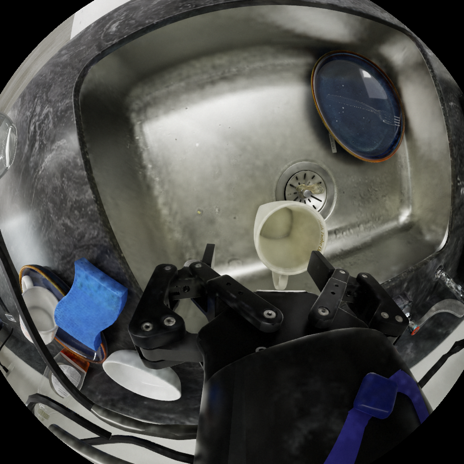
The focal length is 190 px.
In the direction the gripper is pointing, how far off is pixel (132,175)? Tell me briefly. Something like 102 millimetres.
Where does the clear plastic fork at (362,105) sit laterally compared with the fingertips? Tell me briefly. Probably 197 millimetres to the right.
From the tips of the fingers, how far forward along the approach axis is the dark blue plate at (369,90)? Tell me briefly. Around 129 millimetres to go.
For the fingers to point straight at the beige mug at (273,226), how much horizontal and vertical travel is needed? Tell me briefly. You'd go 20 millimetres to the right and 9 millimetres up.
what sideways move puts the gripper in line with the dark blue plate at (369,90)? Tell me briefly. 227 millimetres to the right, roughly.
Operator here: in the gripper camera, should I jog up or down to aim at the clear plastic fork at (362,105)? Tell me briefly. Move the hand up.
What horizontal-and-vertical displacement aligns the gripper with pixel (200,99)? Tell me briefly. About 82 millimetres to the left and 198 millimetres up.
